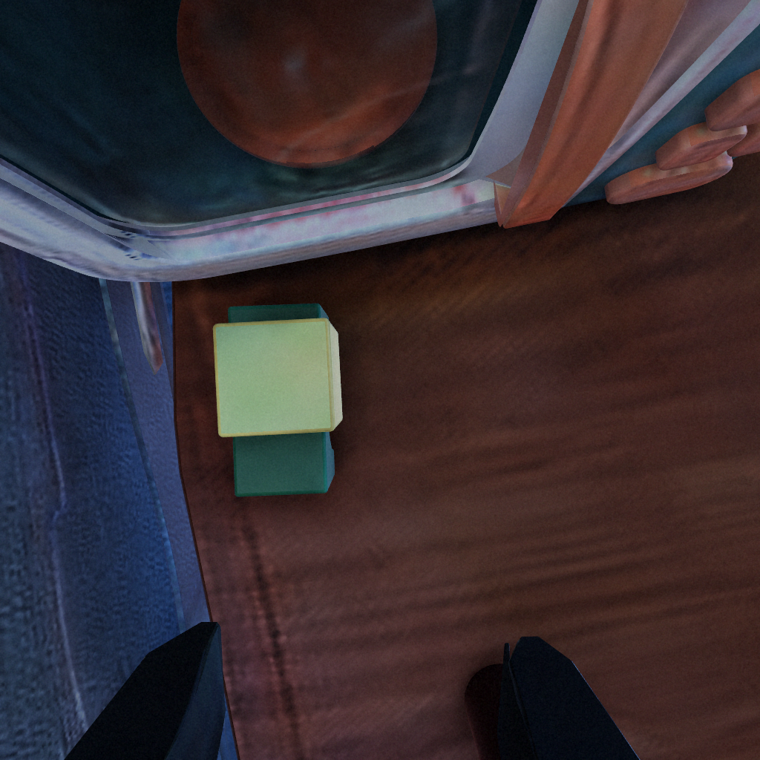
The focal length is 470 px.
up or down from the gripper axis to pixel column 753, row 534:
down
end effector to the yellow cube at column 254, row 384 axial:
4.5 cm
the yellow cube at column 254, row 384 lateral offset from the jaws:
2.9 cm to the left
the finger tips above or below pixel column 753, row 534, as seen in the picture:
below
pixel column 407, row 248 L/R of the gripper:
right
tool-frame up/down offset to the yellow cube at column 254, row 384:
4.5 cm up
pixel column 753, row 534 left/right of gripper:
right
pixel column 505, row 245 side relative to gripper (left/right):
right
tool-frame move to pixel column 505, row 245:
5.1 cm to the right / 7.5 cm up / 12.1 cm forward
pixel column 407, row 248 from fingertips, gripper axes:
1.4 cm to the right / 7.4 cm up / 12.0 cm forward
